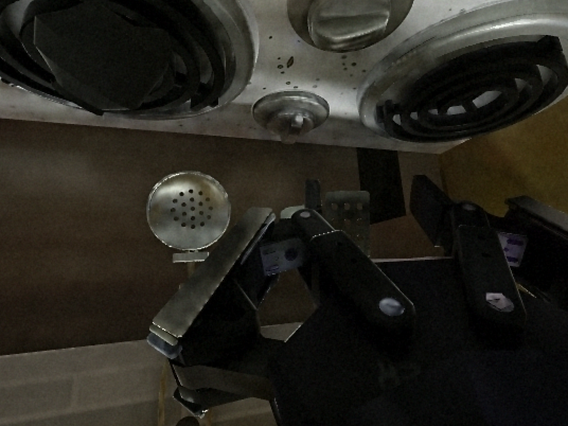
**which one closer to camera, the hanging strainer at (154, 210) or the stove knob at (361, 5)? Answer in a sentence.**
Between the hanging strainer at (154, 210) and the stove knob at (361, 5), the one that comes first in depth is the stove knob.

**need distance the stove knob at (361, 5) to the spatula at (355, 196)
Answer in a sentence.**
The estimated distance from the spatula at (355, 196) to the stove knob at (361, 5) is 107 millimetres.

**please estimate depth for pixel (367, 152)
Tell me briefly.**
Pixel (367, 152) appears at a camera distance of 281 millimetres.

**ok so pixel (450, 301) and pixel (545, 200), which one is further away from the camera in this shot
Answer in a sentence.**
Comparing pixel (545, 200) and pixel (450, 301), the more distant object is pixel (545, 200).

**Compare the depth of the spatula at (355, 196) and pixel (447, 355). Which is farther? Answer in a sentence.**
Of the spatula at (355, 196) and pixel (447, 355), the camera is farther from the spatula at (355, 196).

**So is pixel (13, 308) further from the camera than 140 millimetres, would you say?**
Yes

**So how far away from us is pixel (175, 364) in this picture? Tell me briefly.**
In camera coordinates, pixel (175, 364) has a depth of 79 millimetres.

